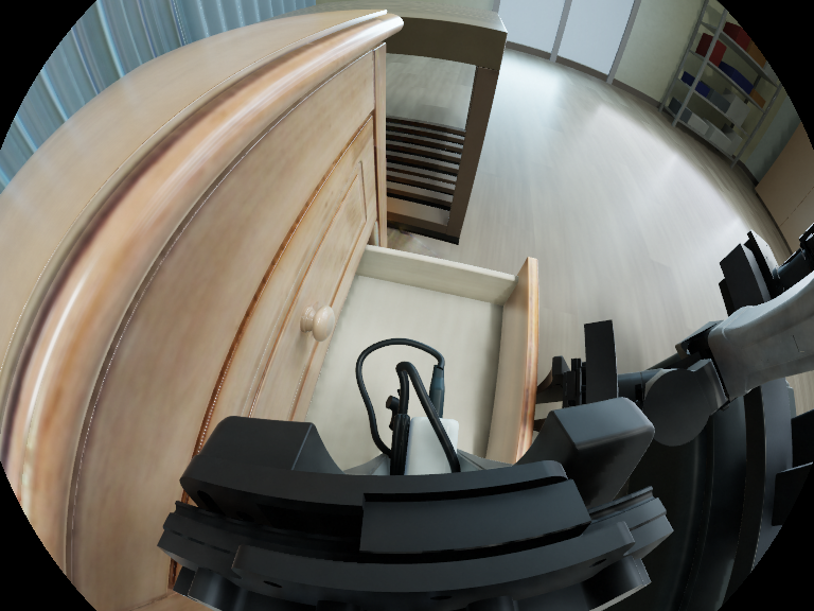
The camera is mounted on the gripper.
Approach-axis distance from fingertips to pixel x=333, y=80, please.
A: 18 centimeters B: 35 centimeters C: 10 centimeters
C: 10 centimeters
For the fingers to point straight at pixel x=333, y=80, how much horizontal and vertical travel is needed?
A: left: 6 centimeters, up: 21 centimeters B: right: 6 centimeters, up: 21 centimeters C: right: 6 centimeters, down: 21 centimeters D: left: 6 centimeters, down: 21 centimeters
A: left: 6 centimeters, up: 21 centimeters
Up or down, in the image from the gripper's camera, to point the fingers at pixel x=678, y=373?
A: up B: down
A: up
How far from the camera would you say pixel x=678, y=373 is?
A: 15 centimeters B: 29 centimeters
A: 15 centimeters
